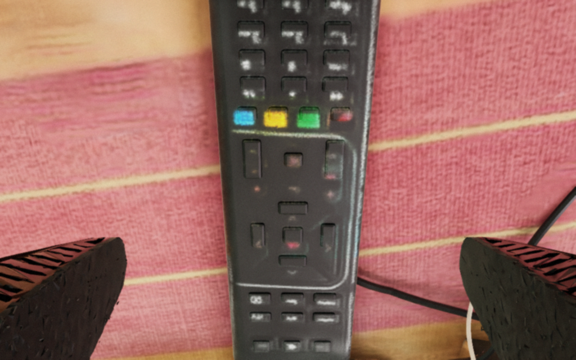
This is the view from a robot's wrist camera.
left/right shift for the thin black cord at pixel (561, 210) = 9.4 cm to the right
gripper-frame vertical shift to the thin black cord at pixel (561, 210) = 1.3 cm down
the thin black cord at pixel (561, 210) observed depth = 17.8 cm
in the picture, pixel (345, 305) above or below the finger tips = below
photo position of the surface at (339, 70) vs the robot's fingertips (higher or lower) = higher
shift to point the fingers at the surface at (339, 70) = 1.4 cm to the right, 3.7 cm up
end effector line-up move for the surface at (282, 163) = 0.3 cm to the left, 0.7 cm up
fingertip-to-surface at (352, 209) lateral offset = 2.0 cm to the right
